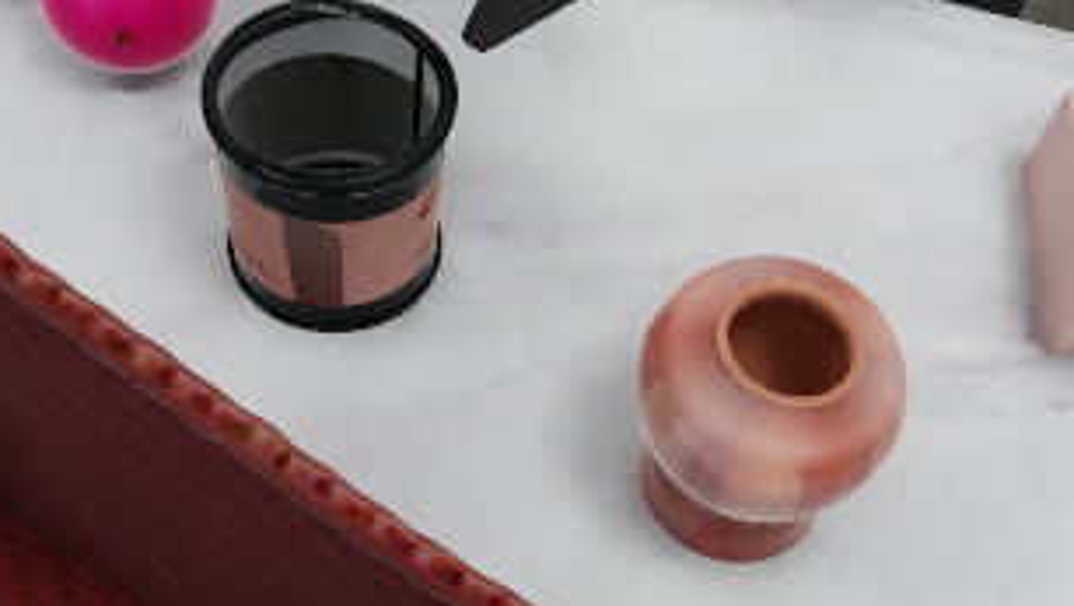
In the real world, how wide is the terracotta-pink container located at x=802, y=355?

0.091 metres

